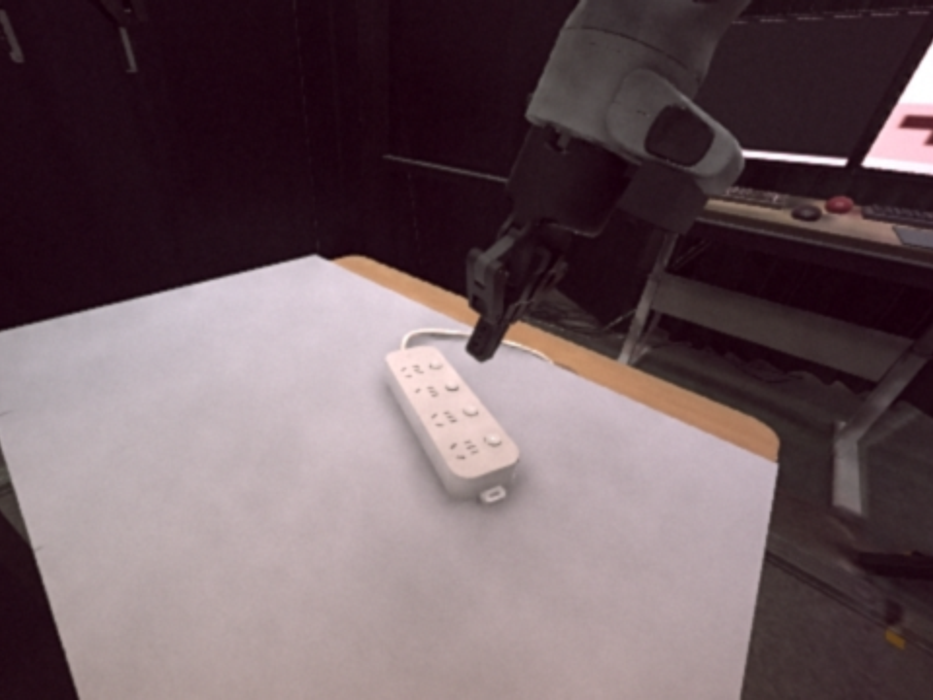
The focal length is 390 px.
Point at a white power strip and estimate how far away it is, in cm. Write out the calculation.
Pixel: (453, 430)
Edges: (420, 441), (483, 406)
Size in pixels = √((483 - 420)² + (441 - 406)²) = 72 px
True size ≈ 7.3 cm
Depth = focal length × true size / size in pixels = 390 × 7.3 / 72 = 39.5 cm
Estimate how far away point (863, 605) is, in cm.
93.8
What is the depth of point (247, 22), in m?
1.36
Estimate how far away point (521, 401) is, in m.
0.46
